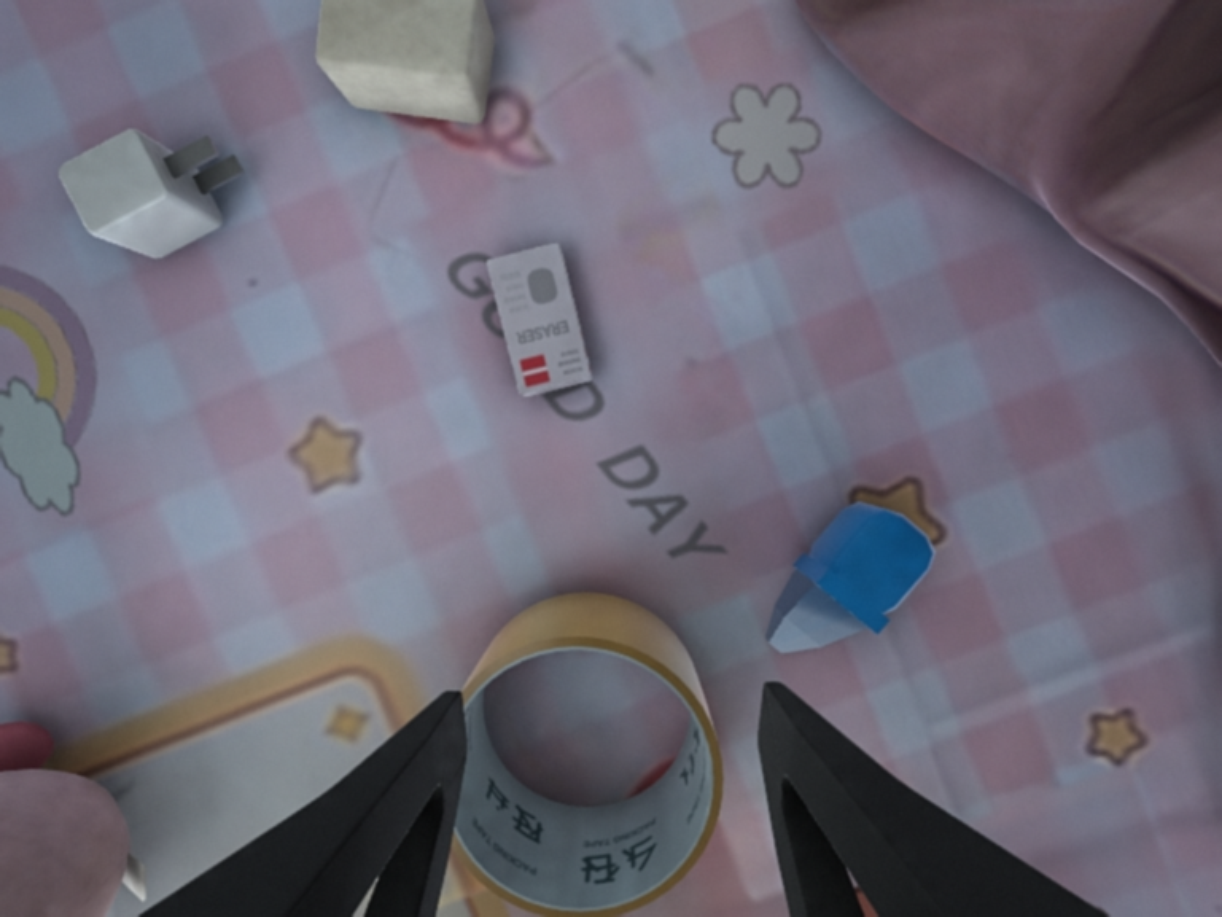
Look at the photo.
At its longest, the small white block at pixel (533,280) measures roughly 1.8 inches.
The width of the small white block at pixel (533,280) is 1.0 inches.
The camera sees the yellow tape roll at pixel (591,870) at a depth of 7.3 inches.
